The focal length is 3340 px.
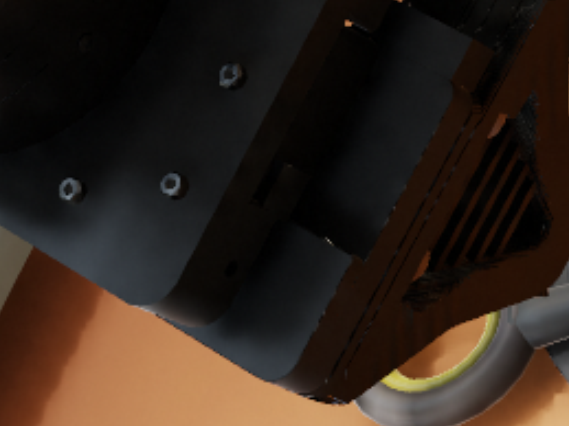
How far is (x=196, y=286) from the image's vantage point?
0.43 metres

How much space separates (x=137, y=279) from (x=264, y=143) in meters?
0.02

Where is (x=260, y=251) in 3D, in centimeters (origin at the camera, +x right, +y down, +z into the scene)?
(-0.3, 0.5, 44.4)

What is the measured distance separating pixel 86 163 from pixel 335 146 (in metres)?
0.03

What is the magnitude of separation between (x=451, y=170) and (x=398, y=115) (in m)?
0.01

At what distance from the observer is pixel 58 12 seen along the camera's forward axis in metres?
0.43

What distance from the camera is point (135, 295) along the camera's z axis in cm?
43.2

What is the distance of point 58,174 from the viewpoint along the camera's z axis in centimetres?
44.3

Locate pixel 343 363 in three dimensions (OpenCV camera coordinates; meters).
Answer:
(0.008, 0.020, 0.444)

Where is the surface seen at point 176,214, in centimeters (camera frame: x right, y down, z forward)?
(-1.4, 0.0, 43.1)

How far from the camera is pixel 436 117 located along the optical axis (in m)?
0.44

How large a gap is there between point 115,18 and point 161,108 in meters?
0.01

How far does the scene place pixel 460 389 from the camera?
63.9cm

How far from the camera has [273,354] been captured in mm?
438

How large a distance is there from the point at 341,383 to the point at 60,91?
5.4 cm

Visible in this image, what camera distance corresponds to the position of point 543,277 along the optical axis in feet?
1.66

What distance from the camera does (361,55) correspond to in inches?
17.35
